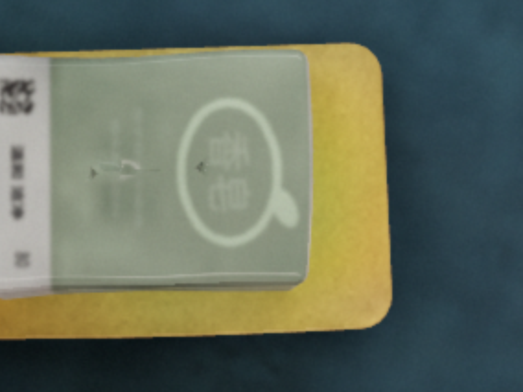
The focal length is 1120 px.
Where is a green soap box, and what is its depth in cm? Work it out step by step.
Location: (162, 172)
Opposite edges: (145, 55), (149, 290)
Span in pixels = √((149 − 145)² + (290 − 55)²) = 235 px
Actual span ≈ 5.2 cm
Distance = focal length × actual span / span in pixels = 1120 × 5.2 / 235 = 24.8 cm
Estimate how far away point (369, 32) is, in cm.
29.9
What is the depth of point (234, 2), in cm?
29.9
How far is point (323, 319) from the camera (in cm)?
26.9
